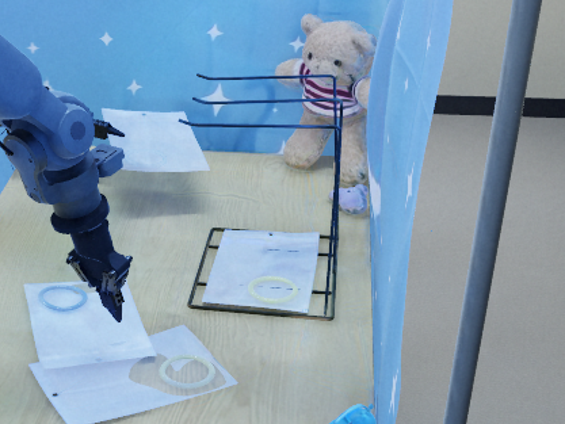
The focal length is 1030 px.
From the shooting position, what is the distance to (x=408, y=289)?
3.087 meters

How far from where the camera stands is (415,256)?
3.270 metres

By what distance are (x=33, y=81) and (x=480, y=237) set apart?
1.703 feet

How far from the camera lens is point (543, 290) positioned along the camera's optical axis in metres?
3.121

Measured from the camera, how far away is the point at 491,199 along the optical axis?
2.934 ft

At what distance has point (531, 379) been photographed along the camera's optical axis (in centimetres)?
270.6

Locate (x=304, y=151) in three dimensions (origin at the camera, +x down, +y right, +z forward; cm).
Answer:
(-11.4, 3.8, 197.0)

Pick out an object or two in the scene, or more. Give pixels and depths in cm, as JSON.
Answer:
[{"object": "black wire storage rack", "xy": [335, 263], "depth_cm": 162.5}, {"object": "white rectangular packet", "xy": [140, 388], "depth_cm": 133.3}]

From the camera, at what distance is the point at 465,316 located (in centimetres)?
94.9

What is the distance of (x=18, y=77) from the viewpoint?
1109 millimetres

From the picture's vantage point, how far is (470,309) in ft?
3.092

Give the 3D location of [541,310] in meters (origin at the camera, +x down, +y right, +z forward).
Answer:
(0.282, 0.720, 3.016)
